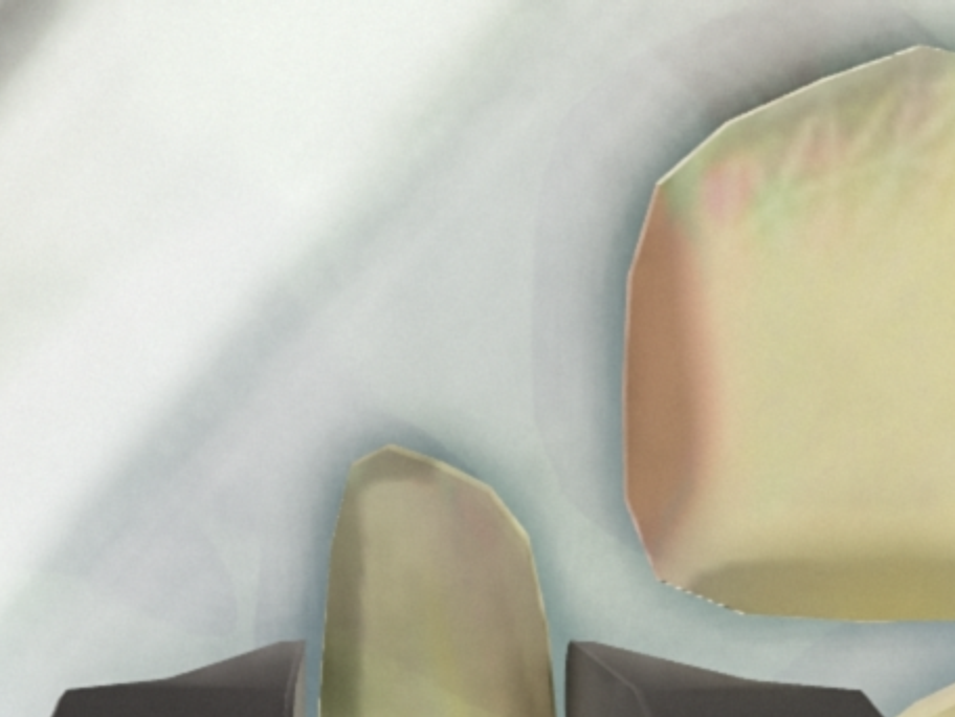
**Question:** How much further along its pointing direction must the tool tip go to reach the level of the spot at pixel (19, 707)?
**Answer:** 8 millimetres

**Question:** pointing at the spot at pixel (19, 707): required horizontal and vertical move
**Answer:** 32 millimetres left, 3 millimetres down

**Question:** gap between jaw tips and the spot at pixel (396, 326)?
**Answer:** 27 millimetres

